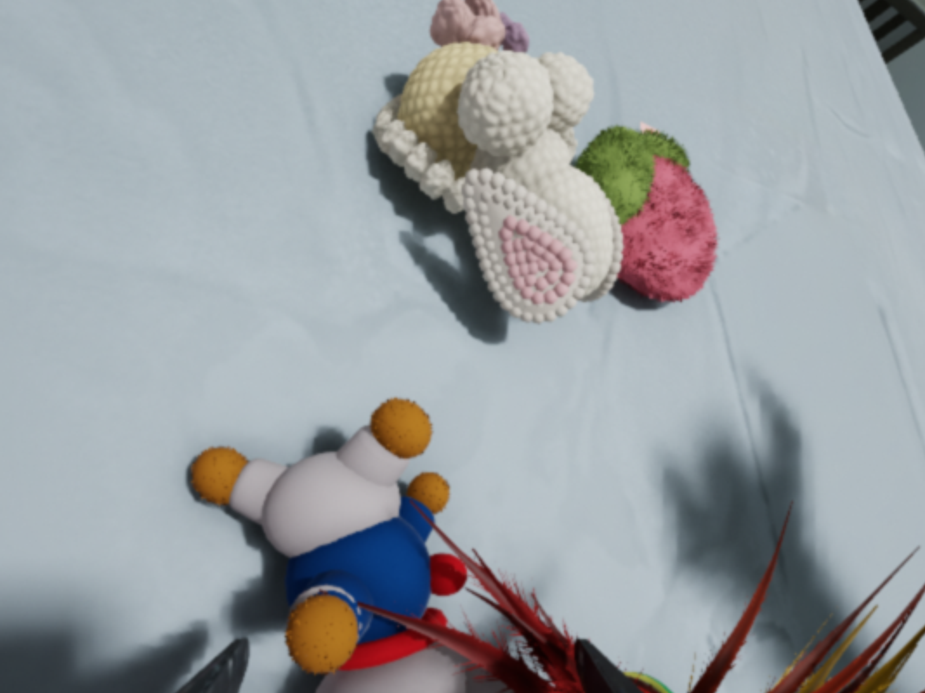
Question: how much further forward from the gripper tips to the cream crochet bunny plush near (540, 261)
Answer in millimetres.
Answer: approx. 85 millimetres

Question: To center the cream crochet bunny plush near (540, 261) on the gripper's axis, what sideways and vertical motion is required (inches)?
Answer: right 1.8 inches and up 3.6 inches

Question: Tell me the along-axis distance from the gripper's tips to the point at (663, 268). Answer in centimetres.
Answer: approx. 15.1 centimetres

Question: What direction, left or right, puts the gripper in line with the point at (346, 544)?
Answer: left

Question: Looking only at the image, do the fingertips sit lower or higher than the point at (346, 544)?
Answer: lower

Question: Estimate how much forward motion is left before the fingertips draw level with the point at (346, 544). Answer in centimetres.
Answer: approx. 1.2 centimetres

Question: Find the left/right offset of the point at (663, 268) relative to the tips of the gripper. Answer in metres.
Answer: right 0.123 metres

